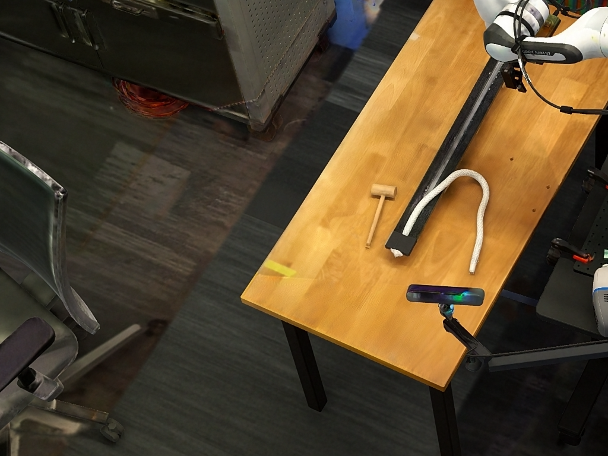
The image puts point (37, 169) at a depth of 4.35 m.
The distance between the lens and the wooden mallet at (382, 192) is 4.50 m.
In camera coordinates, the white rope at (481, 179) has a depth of 4.48 m.
